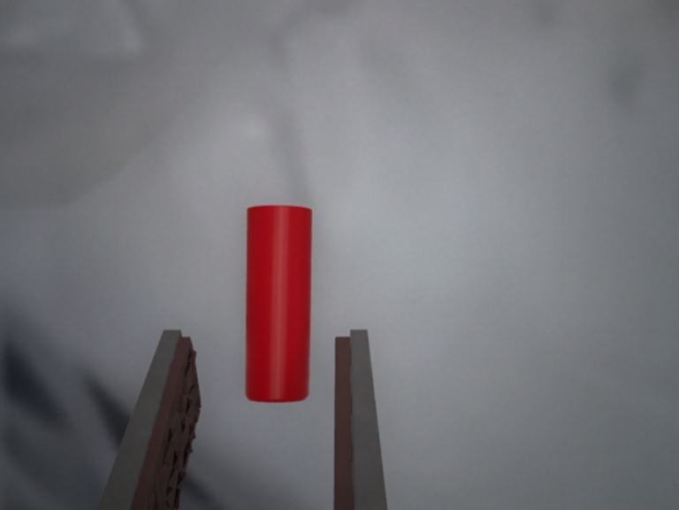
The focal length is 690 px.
[request] What depth would a depth sensor at the camera report for the red cylinder located at 268,351? Don't use digits.
[reply] One hundred fifty-three millimetres.
[request] What distance is there between the red cylinder located at 268,351 and pixel 42,147? Don't use digits.
[reply] Seventy-seven millimetres.
[request] need distance pixel 64,226 to pixel 92,351
Don't use digits.
[reply] Thirty-one millimetres.
[request] how far away is pixel 224,351 from the camera in this shot
Don't use digits.
[reply] One hundred sixty-seven millimetres.
[request] Give me the depth of pixel 42,147. Don't use digits.
[reply] One hundred seventy millimetres.
